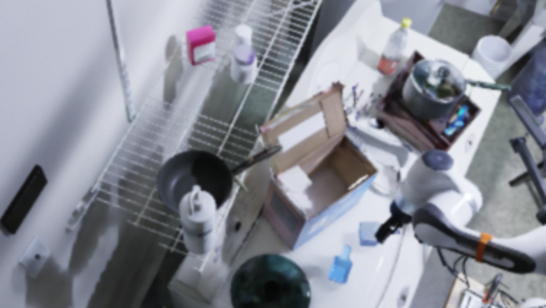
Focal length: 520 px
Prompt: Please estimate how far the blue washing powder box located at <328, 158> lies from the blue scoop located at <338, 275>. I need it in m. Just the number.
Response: 0.37

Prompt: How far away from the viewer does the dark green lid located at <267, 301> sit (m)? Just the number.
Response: 1.53

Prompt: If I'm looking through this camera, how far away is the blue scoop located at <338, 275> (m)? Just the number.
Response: 1.60

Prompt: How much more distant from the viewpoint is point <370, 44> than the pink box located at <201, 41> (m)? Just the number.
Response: 0.59

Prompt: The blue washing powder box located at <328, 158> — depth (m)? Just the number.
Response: 1.68

